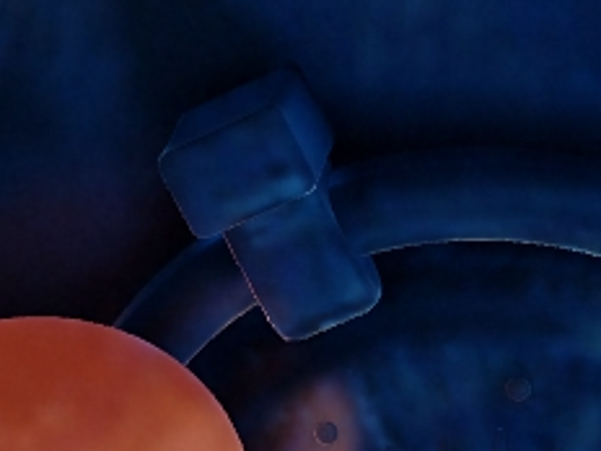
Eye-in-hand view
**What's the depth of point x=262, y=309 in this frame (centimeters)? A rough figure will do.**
15 centimetres

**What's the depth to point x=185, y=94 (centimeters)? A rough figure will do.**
15 centimetres

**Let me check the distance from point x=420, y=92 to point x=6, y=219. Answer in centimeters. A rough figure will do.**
3 centimetres

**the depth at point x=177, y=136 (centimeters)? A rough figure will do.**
14 centimetres

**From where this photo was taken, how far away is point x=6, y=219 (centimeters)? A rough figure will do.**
15 centimetres

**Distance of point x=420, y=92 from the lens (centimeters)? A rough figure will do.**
15 centimetres

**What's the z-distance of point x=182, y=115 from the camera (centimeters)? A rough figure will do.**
15 centimetres

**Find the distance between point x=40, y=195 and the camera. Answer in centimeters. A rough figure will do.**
15 centimetres

